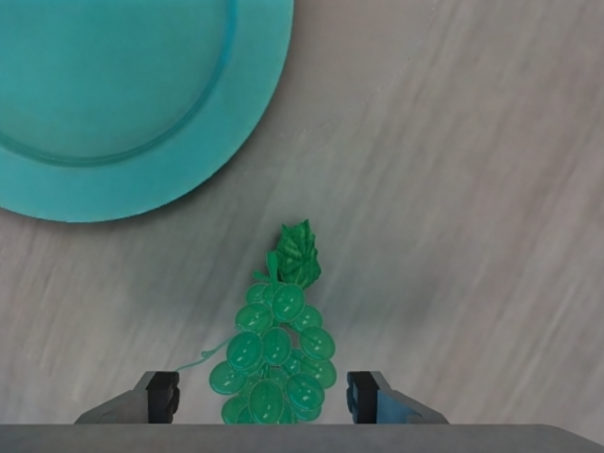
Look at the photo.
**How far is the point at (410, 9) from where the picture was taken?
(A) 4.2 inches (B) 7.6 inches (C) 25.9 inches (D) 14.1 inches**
(B) 7.6 inches

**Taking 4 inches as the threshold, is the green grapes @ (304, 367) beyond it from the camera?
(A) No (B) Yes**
(B) Yes

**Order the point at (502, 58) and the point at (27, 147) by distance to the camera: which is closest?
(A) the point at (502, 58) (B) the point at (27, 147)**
(B) the point at (27, 147)

